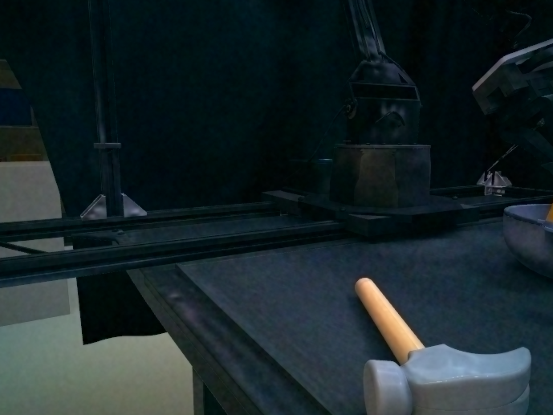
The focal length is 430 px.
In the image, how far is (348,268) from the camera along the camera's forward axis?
0.383 m

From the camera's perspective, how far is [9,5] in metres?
0.511

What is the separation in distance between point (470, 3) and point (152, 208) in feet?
1.414

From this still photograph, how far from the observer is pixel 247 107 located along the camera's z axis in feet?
2.085

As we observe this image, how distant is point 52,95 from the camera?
0.518m

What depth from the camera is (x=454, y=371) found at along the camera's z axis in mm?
162

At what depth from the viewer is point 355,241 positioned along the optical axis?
48.9 cm

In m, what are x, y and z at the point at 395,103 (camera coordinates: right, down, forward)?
(0.150, -0.131, 0.544)

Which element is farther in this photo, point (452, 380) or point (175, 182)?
point (175, 182)

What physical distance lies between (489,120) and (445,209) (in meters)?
0.487

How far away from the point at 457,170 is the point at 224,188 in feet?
1.645

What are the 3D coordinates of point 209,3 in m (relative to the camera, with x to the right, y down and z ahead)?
(-0.089, -0.269, 0.572)

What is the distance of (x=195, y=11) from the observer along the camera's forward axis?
0.560 meters

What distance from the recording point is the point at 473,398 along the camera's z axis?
0.518 ft

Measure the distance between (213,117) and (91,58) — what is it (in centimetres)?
16.4

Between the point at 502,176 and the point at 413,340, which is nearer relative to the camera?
the point at 413,340

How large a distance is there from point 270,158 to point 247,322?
44.6cm

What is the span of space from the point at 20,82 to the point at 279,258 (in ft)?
1.255

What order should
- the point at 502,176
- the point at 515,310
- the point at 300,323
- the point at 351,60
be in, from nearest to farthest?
the point at 300,323, the point at 515,310, the point at 351,60, the point at 502,176

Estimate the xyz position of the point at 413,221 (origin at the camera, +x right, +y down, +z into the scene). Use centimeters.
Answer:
(15.2, 1.5, 47.3)

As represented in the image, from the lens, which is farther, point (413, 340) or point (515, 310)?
point (515, 310)

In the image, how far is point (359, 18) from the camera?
0.592m

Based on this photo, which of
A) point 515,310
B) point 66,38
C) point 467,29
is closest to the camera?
point 515,310
